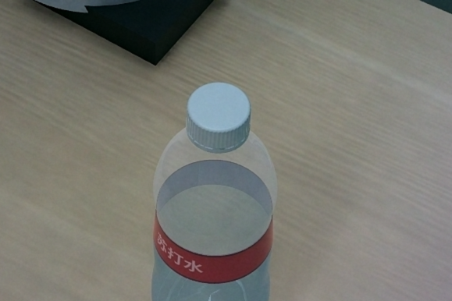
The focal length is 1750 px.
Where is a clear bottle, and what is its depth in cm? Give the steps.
Location: (225, 225)
Endpoints: (153, 234), (273, 240)
Apparent size = sqrt((273 - 153)^2 + (240 - 234)^2) = 120 px
Actual size ≈ 6.1 cm
Depth = focal length * actual size / apparent size = 1750 * 6.1 / 120 = 89.0 cm
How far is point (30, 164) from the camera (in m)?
1.01
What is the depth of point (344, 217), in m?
0.99
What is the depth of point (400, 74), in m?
1.05
